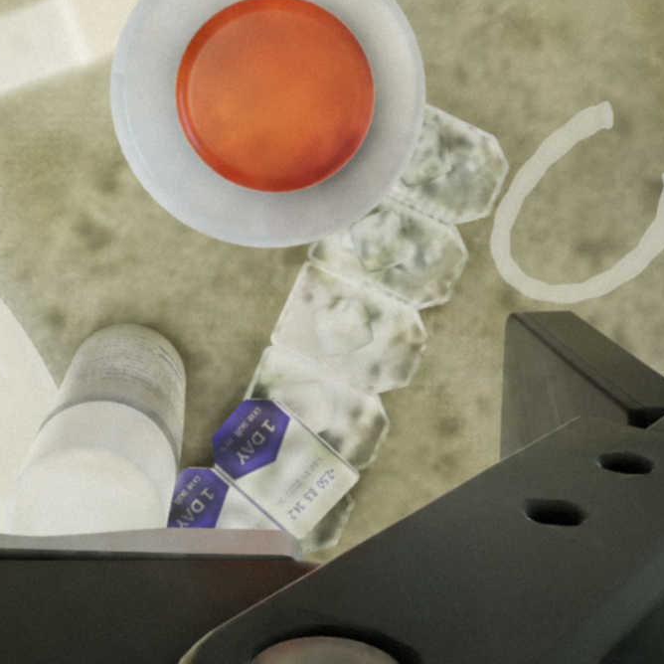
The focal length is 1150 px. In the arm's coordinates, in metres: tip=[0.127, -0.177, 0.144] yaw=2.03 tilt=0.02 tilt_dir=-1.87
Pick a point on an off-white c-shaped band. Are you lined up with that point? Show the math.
Off-white c-shaped band: pixel (648, 248)
Spot straight below the gripper: (175, 194)
Error right in the image ≈ 0.143 m
Error up in the image ≈ -0.016 m
Image right, in the arm's axes = (cos(yaw), sin(yaw)) = (cos(2.03), sin(2.03)) = (-0.443, 0.896)
Image up, in the arm's axes = (-sin(yaw), cos(yaw)) = (-0.896, -0.443)
Move = error right × image right + error up × image up = 0.143 × (-0.443, 0.896) + (-0.016) × (-0.896, -0.443) = (-0.049, 0.135) m
Target = tip + move = (0.127, -0.177) + (-0.049, 0.135) = (0.078, -0.042) m
Length of the move = √((-0.049)² + 0.135²) = 0.144 m
Lined up (within 0.02 m)? 0.144 ≥ 0.02, so no
